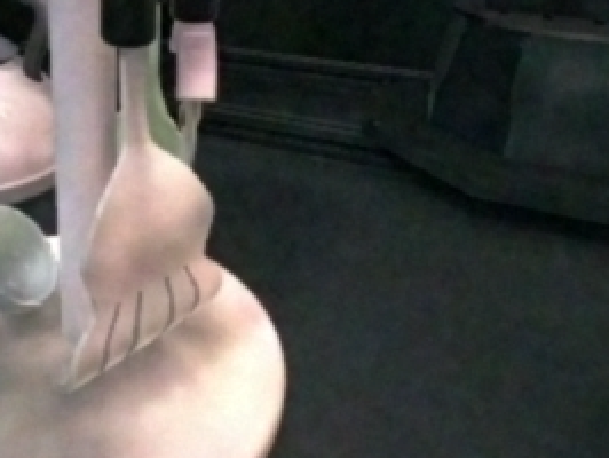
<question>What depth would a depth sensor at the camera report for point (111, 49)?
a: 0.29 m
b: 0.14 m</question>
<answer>b</answer>
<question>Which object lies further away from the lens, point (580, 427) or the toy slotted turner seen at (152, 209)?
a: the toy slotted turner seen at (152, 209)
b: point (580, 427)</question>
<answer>b</answer>
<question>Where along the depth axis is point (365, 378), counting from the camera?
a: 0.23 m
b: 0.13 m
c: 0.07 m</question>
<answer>a</answer>
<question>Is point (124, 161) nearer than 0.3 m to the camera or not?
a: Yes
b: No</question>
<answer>a</answer>
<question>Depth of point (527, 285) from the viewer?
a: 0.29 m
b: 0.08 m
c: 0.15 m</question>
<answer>a</answer>
